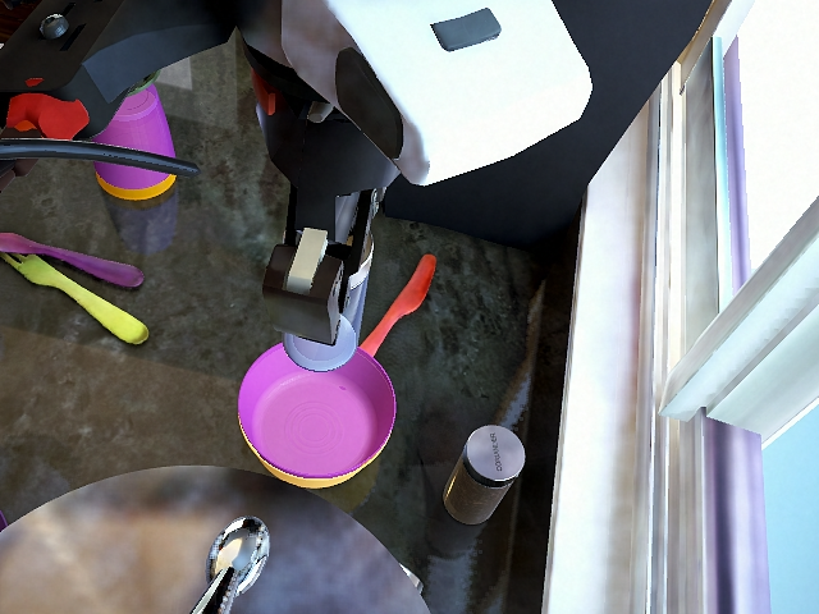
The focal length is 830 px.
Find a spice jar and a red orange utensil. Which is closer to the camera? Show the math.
Spice jar: at (466, 507), depth ≈ 63.0 cm
Red orange utensil: at (407, 299), depth ≈ 76.3 cm
Comparison: 63.0 < 76.3
Closer: spice jar
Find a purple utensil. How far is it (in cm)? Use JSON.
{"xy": [22, 247], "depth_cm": 72.7}
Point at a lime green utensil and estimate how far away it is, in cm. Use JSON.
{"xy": [113, 315], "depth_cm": 70.7}
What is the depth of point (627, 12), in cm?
62.5
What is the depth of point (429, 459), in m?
0.68
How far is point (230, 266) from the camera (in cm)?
76.0
